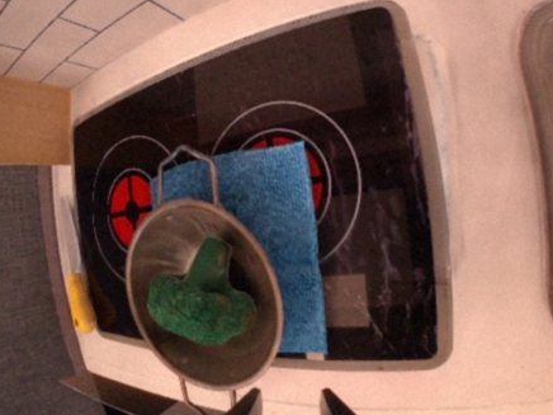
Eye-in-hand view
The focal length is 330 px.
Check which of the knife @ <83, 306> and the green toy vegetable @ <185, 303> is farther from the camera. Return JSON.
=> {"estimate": "knife"}
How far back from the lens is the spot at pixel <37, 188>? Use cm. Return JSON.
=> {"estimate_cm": 33.1}
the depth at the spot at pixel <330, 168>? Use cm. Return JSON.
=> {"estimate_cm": 16.1}
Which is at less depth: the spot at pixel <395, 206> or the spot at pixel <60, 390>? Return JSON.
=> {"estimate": "spot at pixel <395, 206>"}
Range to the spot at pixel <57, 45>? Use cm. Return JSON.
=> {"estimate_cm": 18.8}
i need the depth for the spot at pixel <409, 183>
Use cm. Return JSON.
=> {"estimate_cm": 14.5}
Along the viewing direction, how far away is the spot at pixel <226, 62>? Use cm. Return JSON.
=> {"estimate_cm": 18.4}
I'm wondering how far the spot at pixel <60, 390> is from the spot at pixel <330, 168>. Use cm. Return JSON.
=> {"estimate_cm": 40.7}
